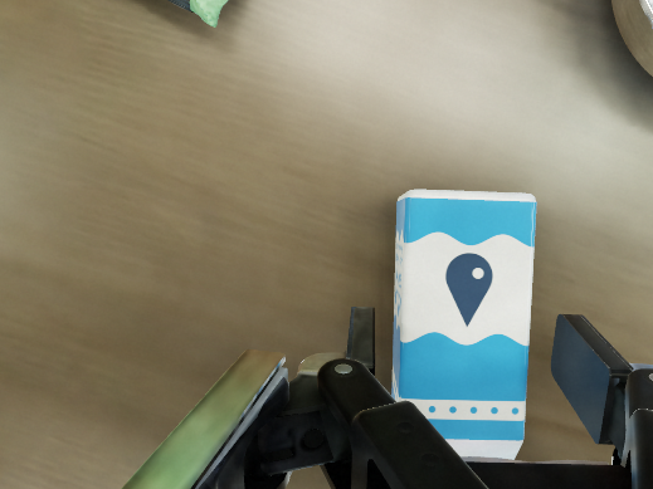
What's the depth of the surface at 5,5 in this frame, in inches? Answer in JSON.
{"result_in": 7.8}
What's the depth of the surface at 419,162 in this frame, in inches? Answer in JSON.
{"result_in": 7.5}
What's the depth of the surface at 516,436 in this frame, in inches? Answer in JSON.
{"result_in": 6.1}
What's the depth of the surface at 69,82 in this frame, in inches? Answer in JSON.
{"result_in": 7.8}
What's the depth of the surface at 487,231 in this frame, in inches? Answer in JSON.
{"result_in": 5.9}
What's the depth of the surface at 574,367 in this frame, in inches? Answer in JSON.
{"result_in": 5.6}
